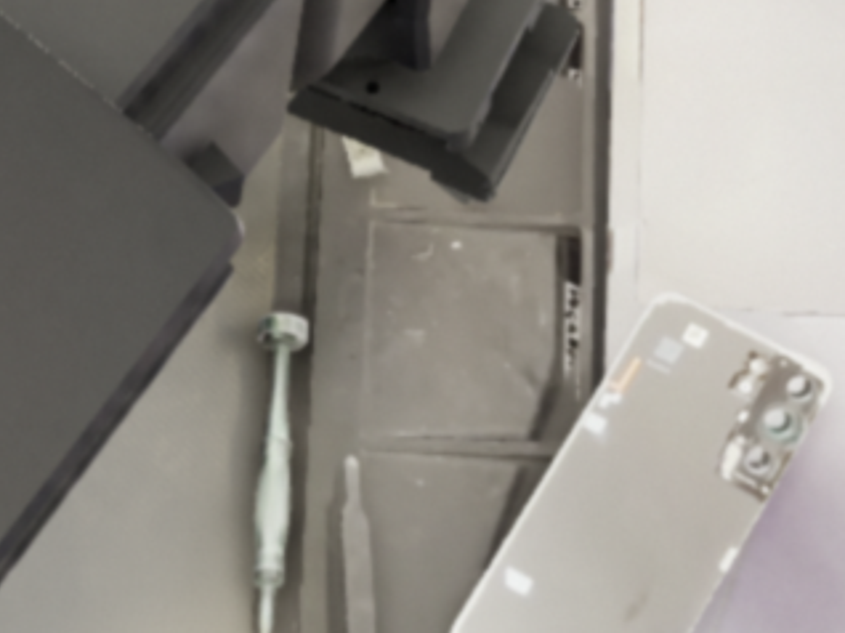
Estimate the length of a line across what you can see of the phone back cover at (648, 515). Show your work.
Actual span: about 6.7 cm
Opposite edges: (553, 460), (731, 563)
Apparent span = sqrt((731 - 553)^2 + (563 - 460)^2) = 206 px
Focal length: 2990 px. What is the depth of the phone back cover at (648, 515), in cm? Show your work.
Distance = focal length * actual span / apparent span = 2990 * 6.7 / 206 = 97.2 cm
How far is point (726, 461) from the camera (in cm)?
96.6
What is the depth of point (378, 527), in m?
0.96
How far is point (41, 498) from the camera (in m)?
0.57
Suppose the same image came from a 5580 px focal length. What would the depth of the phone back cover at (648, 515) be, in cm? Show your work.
Distance = focal length * actual span / apparent span = 5580 * 6.7 / 206 = 181.5 cm
